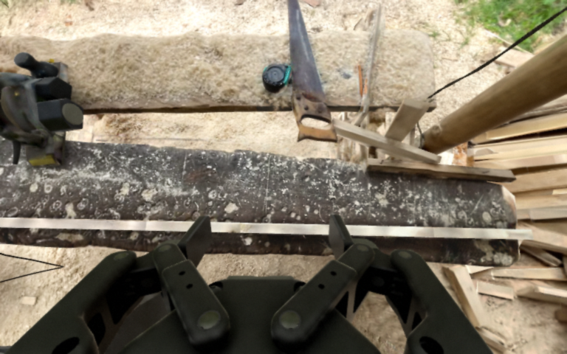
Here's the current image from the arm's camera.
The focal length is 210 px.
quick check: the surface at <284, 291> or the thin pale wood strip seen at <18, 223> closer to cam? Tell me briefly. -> Should be the surface at <284, 291>.
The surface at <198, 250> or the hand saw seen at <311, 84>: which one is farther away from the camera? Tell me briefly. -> I'd go with the hand saw seen at <311, 84>.
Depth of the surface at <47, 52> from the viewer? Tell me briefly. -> 64.0 centimetres from the camera.
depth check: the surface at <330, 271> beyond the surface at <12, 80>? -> no
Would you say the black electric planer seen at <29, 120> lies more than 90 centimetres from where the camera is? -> no
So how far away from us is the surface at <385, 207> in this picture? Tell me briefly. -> Depth: 55.2 centimetres.
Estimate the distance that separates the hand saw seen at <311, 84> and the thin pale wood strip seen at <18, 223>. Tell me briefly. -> The distance is about 85.6 centimetres.
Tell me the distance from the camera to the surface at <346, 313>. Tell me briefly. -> 8.8 centimetres.
